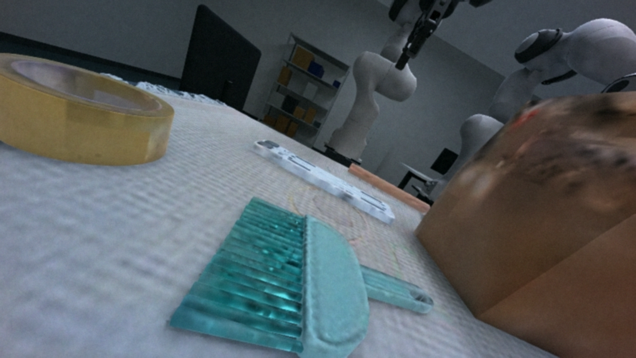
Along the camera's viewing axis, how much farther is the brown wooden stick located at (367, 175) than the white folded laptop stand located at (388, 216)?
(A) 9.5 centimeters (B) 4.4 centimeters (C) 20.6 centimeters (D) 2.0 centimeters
(C) 20.6 centimeters

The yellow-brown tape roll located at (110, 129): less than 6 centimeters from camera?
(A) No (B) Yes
(A) No

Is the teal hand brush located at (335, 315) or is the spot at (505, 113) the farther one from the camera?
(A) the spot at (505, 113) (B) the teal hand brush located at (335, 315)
(A) the spot at (505, 113)

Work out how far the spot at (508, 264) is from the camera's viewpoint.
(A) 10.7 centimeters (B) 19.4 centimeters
(B) 19.4 centimeters

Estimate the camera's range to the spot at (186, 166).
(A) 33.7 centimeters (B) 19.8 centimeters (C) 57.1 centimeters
(B) 19.8 centimeters

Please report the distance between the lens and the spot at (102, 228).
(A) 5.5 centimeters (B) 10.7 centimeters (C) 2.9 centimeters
(B) 10.7 centimeters

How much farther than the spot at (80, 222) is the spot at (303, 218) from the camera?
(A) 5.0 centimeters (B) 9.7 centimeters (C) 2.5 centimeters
(B) 9.7 centimeters

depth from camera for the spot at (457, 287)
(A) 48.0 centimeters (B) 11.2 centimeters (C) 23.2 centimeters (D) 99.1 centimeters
(C) 23.2 centimeters

